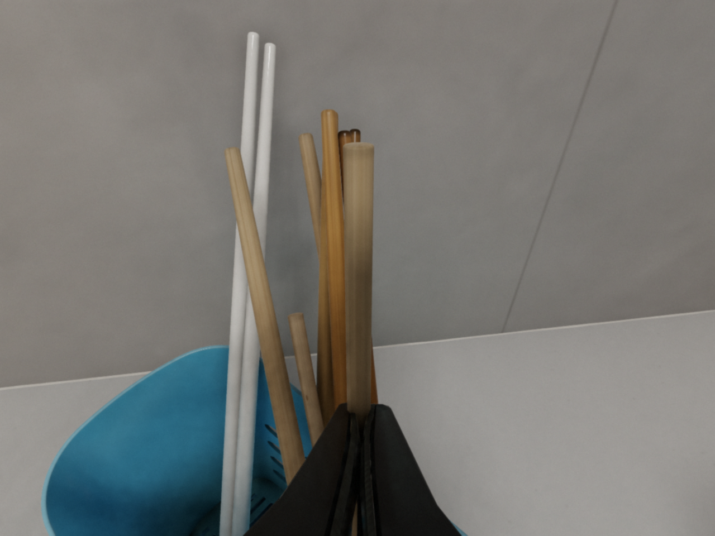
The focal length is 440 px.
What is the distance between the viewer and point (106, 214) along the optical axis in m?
0.233

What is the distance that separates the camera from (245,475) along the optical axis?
177mm

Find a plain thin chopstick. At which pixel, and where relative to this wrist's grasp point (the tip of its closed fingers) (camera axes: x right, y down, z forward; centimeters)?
[355,199], offset (-0.1, -4.5, -2.6)

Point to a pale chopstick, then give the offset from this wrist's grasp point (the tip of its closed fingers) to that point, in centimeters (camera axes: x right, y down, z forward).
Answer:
[265, 335], offset (-2.8, -1.4, 3.7)

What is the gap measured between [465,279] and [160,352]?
0.220 meters

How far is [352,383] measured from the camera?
0.275 feet

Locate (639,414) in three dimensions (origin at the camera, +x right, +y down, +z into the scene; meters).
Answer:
(0.192, 0.099, 0.302)

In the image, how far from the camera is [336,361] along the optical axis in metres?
0.133

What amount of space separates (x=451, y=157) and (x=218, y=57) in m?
0.123

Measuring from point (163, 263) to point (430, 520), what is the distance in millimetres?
242

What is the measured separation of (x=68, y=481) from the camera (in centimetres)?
15.1

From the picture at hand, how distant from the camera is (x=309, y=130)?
21.6 centimetres

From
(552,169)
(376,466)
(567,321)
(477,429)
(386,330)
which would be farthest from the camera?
(567,321)

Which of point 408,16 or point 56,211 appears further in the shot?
point 56,211

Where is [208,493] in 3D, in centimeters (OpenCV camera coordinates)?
(-7.8, 11.8, 23.2)

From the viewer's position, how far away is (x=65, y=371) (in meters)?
0.314

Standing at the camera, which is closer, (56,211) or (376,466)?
(376,466)

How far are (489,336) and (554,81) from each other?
198mm

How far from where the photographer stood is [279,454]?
0.218 meters

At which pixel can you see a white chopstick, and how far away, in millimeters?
(242, 519), 180 millimeters
